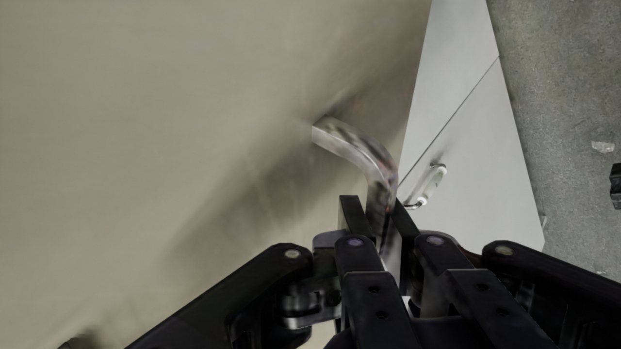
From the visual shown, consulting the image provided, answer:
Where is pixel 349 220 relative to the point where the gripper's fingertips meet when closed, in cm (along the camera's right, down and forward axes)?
(-0.9, -0.3, -2.6)

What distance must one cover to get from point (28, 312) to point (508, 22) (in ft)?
4.13

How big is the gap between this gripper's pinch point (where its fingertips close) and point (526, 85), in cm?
119.1

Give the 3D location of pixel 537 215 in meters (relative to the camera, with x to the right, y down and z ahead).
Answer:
(0.674, 0.123, 1.257)

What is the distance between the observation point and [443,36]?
33.53 inches

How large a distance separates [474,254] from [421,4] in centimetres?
11.0

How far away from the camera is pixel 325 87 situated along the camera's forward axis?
0.446 ft

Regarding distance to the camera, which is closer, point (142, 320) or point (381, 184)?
point (142, 320)

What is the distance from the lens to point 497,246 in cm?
12.2

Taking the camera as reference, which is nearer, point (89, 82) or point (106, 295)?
point (89, 82)

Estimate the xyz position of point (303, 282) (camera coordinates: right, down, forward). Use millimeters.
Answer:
(-2, 29, 114)

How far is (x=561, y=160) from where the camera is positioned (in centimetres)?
123.8

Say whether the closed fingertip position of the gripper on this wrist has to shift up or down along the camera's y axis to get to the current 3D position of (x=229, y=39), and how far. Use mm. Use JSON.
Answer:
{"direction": "up", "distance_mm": 47}

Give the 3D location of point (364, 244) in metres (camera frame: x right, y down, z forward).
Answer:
(0.016, 0.020, 0.122)

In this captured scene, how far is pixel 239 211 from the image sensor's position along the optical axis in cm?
12.2

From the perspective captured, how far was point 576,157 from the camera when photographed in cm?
120.8

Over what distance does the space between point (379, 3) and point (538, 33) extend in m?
1.14

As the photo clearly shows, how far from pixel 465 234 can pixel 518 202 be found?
0.35 m

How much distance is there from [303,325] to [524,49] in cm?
122.0

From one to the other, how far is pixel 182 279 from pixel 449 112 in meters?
0.82

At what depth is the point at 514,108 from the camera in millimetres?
1232

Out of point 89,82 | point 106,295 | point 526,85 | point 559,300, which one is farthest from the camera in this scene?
point 526,85

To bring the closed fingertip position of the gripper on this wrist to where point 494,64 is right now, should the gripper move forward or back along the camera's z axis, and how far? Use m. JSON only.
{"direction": "forward", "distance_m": 0.880}

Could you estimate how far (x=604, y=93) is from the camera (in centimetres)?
107.8

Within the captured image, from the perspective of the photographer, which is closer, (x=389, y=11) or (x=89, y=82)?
(x=89, y=82)

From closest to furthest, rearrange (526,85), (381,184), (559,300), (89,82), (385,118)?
(89,82) → (559,300) → (381,184) → (385,118) → (526,85)

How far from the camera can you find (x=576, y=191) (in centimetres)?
126.5
